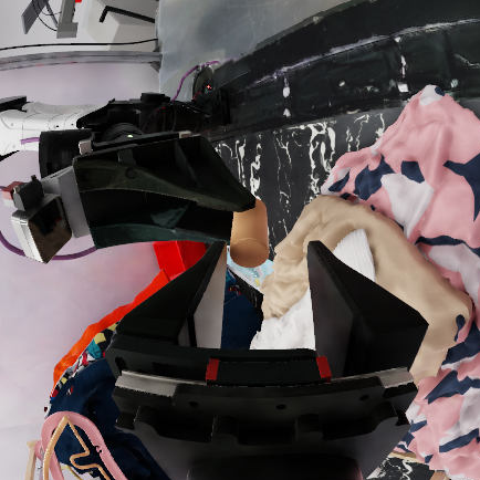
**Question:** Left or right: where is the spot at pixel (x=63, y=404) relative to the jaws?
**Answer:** left

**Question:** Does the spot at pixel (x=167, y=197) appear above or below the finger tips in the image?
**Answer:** above

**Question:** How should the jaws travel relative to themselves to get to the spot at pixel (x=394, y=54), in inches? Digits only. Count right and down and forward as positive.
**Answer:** (5.3, -6.3, 4.7)

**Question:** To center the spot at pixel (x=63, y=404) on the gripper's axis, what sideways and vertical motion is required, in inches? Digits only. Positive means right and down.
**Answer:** (-12.3, 12.1)

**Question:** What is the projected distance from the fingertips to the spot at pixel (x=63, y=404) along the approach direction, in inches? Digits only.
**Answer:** 1.8

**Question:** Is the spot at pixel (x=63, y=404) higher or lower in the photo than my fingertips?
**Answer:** lower

